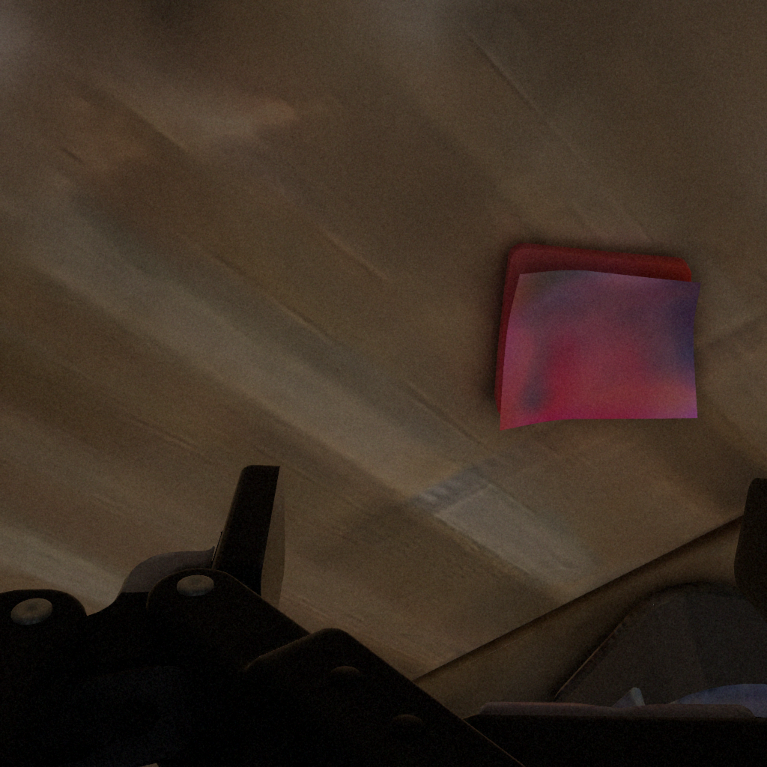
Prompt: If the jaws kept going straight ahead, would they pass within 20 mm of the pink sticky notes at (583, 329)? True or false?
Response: False

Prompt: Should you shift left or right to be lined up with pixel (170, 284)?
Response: Left, that's it.

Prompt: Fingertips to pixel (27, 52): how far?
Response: 145 mm in a straight line.

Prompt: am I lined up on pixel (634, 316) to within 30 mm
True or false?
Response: False

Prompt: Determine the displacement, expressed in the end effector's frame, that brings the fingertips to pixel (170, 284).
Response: It's 81 mm left, 21 mm up and 90 mm forward in the gripper's frame.

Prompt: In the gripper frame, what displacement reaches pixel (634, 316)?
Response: In the end effector's own frame, reaching pixel (634, 316) takes a move of 54 mm right, 10 mm up and 94 mm forward.

